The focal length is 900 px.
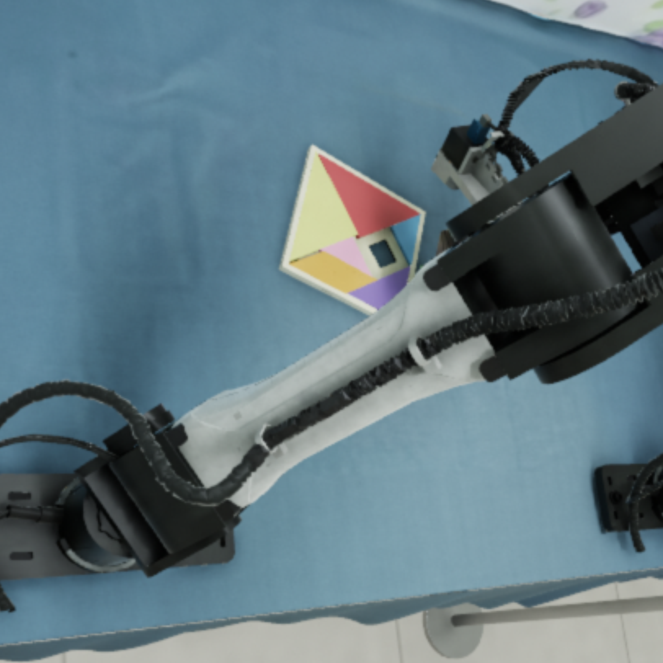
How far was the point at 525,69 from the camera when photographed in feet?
3.500

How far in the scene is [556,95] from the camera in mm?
1084

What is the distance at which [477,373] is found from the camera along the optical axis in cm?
43.1

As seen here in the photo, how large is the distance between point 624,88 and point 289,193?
1.031 ft

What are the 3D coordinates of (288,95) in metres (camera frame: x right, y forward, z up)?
(-0.039, 0.863, 0.216)

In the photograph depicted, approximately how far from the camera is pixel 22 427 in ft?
2.088

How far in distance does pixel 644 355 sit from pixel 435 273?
683 millimetres

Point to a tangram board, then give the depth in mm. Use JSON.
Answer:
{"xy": [302, 186], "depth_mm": 829}

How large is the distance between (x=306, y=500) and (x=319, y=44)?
447mm

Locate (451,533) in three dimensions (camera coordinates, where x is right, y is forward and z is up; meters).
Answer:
(0.109, 0.804, -0.183)

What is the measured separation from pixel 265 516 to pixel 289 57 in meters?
0.436

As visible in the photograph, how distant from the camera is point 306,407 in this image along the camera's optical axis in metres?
0.474

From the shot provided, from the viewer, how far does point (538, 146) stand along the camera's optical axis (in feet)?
3.405

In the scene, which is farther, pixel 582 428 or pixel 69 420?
pixel 582 428

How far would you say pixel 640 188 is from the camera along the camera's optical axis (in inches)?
17.32

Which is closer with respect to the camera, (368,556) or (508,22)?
(368,556)

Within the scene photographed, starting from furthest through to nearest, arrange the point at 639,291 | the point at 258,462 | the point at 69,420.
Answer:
1. the point at 69,420
2. the point at 258,462
3. the point at 639,291

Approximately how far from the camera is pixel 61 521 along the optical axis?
0.602 m
